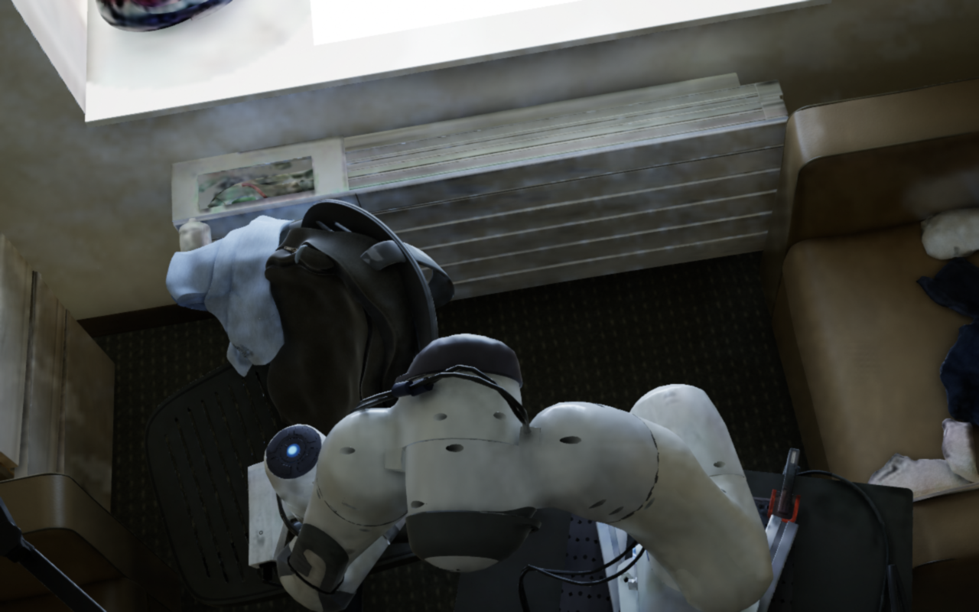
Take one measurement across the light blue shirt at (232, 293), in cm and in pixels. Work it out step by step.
Physical span: about 17.2 cm
Endpoints: (167, 289), (272, 297)
Span in pixels = sqrt((272 - 167)^2 + (297 - 289)^2) = 105 px
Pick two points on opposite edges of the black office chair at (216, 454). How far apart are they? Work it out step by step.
Physical span: about 41.6 cm
Endpoints: (215, 368), (218, 607)
Span in pixels = sqrt((218 - 215)^2 + (607 - 368)^2) = 239 px
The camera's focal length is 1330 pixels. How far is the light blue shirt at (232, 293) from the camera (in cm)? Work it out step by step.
Depth = focal length * physical span / span in pixels = 1330 * 17.2 / 105 = 217.9 cm
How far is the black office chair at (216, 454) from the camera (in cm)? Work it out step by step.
Depth = focal length * physical span / span in pixels = 1330 * 41.6 / 239 = 231.5 cm
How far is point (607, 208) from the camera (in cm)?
245.4
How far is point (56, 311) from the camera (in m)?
2.51
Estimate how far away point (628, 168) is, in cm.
234.5
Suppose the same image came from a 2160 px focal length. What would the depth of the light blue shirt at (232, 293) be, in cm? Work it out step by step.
Depth = focal length * physical span / span in pixels = 2160 * 17.2 / 105 = 353.8 cm
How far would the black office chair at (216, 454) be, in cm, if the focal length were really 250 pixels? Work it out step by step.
Depth = focal length * physical span / span in pixels = 250 * 41.6 / 239 = 43.5 cm
